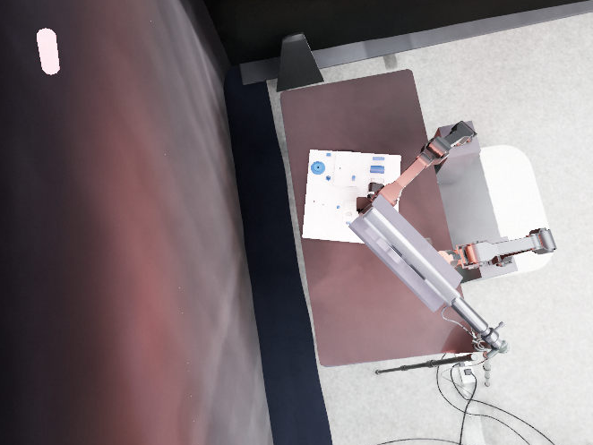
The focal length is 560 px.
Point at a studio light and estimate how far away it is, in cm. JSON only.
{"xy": [391, 249], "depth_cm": 169.4}
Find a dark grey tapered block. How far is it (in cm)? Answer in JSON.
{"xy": [304, 73], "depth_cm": 335.9}
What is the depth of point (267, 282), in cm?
316.5
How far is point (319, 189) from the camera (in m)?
2.389
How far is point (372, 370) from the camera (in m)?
2.969
